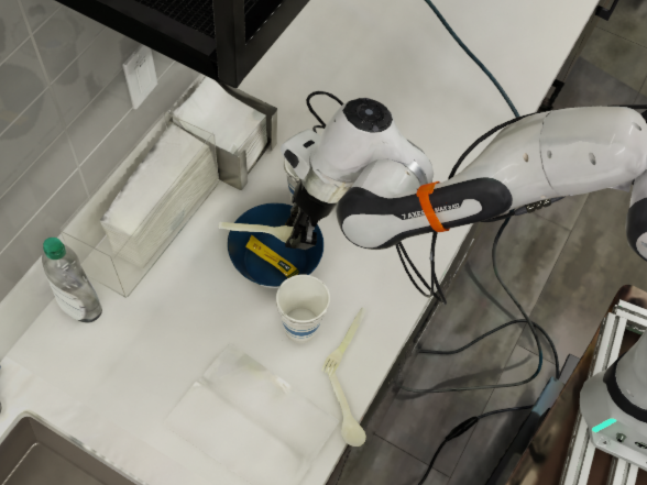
**Please tell me the depth of the napkin holder near (154, 241) as seen from the camera. Use m.**
Around 1.46m.

**Depth estimate for the paper cup near (297, 305), please. Use m.**
The depth is 1.44m.

**How much farther from the camera is the spot at pixel (583, 78) than the spot at pixel (216, 306)? Use m.**
The spot at pixel (583, 78) is farther by 1.48m.

**Where along the depth axis is the dish soap bottle near (77, 289), counting from the camera? Use m.**
Around 1.32m.

**From this vantage point, how far off is the flat rectangular sheet near (231, 415)? Use m.**
Maybe 1.36m.

**Distance of the spot at pixel (462, 197) from the lens? Use m.**
Approximately 1.03m.

**Distance, the dish soap bottle near (77, 289) to the flat rectangular sheet near (231, 415)? Use m.**
Just about 0.33m.

